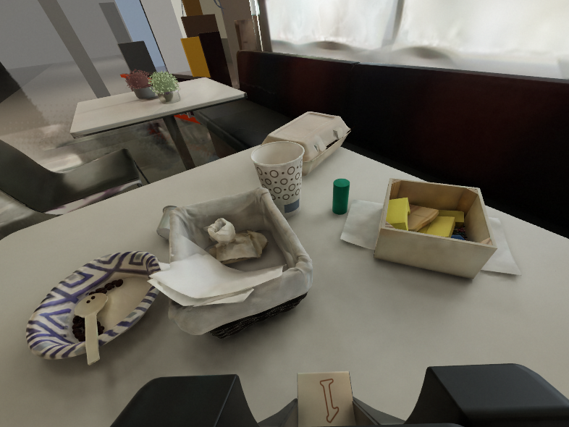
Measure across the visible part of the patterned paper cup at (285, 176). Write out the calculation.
Actual size ≈ 12.7 cm
Edge pixels: (272, 142), (299, 209)
Size in the image = sqrt((299 - 272)^2 + (209 - 142)^2) = 72 px
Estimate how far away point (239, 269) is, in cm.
32.5
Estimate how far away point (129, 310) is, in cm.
30.9
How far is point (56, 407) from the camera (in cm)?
23.6
